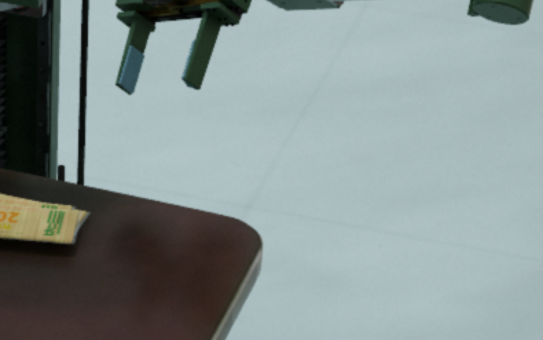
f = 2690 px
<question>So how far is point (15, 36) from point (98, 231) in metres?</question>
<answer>Going straight from point (15, 36) to point (98, 231) covers 0.87 metres.</answer>
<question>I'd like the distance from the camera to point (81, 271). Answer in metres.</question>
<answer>The z-distance from the camera to point (81, 271) is 2.69 metres.</answer>
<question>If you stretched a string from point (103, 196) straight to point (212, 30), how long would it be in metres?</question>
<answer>The straight-line distance between point (103, 196) and point (212, 30) is 0.21 metres.</answer>
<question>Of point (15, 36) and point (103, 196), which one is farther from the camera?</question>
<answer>Of point (103, 196) and point (15, 36), the more remote from the camera is point (15, 36).</answer>
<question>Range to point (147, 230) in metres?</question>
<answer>The camera depth at point (147, 230) is 2.77 metres.</answer>
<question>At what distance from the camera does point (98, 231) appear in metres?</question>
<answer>From the lens, point (98, 231) is about 2.76 metres away.</answer>
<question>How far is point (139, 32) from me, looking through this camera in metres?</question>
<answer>The camera sees point (139, 32) at a depth of 2.87 metres.</answer>
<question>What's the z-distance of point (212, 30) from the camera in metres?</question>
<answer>Along the camera's viewing axis, point (212, 30) is 2.81 metres out.</answer>
